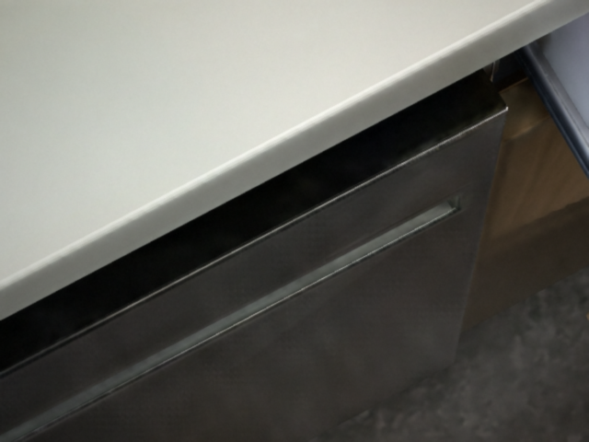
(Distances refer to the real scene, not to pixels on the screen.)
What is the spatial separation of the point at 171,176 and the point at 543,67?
0.671ft

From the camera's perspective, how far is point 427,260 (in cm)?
60.7

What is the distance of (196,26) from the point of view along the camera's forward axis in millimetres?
380

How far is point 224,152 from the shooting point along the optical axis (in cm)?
37.2

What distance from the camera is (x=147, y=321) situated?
0.454 metres

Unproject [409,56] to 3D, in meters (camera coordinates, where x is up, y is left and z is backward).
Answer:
(0.044, -0.031, -0.373)

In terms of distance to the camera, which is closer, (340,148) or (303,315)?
(340,148)

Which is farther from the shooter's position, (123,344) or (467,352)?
(467,352)

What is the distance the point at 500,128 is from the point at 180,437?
0.351 meters

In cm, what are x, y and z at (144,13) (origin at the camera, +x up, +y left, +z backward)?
(5.7, 4.1, -38.3)

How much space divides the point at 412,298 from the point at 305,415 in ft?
0.867

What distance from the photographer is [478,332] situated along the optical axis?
1.225m

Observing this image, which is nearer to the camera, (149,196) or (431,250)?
(149,196)

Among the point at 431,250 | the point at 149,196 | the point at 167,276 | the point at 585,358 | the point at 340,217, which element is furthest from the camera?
the point at 585,358

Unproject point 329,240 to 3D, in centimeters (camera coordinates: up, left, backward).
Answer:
(-0.7, -1.2, -47.6)

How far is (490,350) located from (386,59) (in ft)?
2.869

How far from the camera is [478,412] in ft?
3.972

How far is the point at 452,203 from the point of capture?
0.539 metres

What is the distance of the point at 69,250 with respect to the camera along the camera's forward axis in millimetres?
370

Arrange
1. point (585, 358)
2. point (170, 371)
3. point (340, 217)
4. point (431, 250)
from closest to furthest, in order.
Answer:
point (340, 217)
point (170, 371)
point (431, 250)
point (585, 358)

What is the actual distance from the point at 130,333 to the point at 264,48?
0.409 feet

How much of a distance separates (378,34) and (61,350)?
143 mm

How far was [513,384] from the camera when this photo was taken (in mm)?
1213
